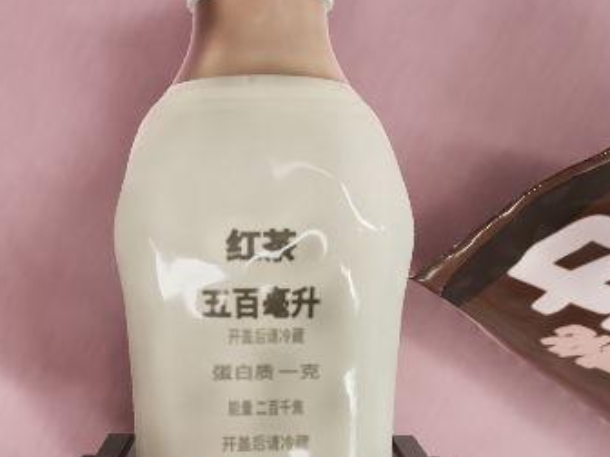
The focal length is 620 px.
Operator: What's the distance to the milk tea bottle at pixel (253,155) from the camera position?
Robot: Approximately 107 millimeters.
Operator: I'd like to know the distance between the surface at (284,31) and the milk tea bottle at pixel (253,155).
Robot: Just about 29 millimeters.
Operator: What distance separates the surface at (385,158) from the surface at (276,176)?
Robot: ~22 millimeters
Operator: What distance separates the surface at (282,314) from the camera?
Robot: Around 109 millimeters.
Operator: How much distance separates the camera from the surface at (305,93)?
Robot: Roughly 114 millimeters from the viewpoint.
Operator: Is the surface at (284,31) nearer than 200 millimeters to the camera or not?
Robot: yep
